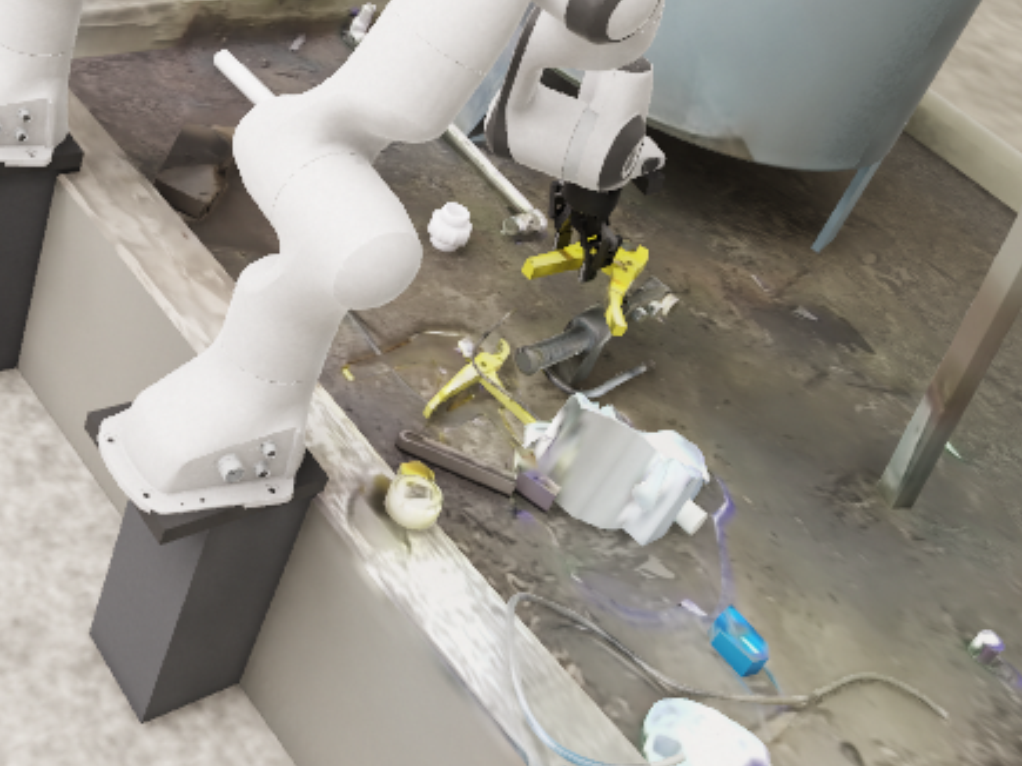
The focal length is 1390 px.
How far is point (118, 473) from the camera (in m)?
1.403
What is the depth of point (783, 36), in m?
2.101
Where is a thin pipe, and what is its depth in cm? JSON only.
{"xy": [513, 226], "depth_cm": 217.8}
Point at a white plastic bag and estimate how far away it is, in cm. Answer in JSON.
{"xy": [602, 445], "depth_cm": 168.2}
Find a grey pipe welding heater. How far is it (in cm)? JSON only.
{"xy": [576, 358], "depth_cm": 191.2}
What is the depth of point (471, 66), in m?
1.233
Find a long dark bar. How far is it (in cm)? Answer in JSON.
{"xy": [522, 466], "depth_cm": 173.4}
